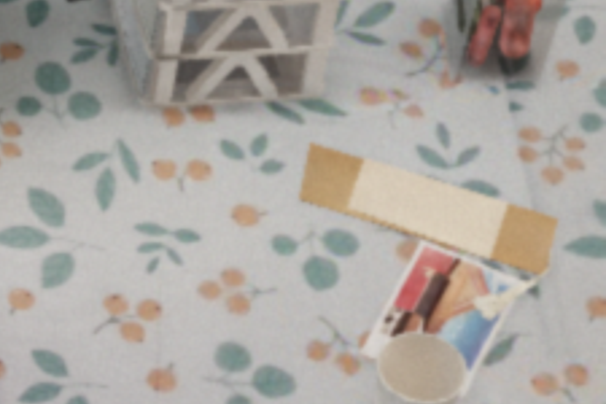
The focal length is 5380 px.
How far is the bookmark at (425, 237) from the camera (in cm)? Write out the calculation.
Real size ≈ 21.3 cm
Opposite edges: (299, 197), (544, 275)
Size in pixels = sqrt((544 - 299)^2 + (275 - 197)^2) = 257 px
Depth = focal length * real size / size in pixels = 5380 * 21.3 / 257 = 445.9 cm
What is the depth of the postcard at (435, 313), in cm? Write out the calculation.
Real size ≈ 9.2 cm
Opposite edges: (393, 292), (492, 342)
Size in pixels = sqrt((492 - 393)^2 + (342 - 292)^2) = 111 px
Depth = focal length * real size / size in pixels = 5380 * 9.2 / 111 = 445.9 cm
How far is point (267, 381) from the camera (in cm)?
436.9
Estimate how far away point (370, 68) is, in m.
4.617
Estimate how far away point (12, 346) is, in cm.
436.6
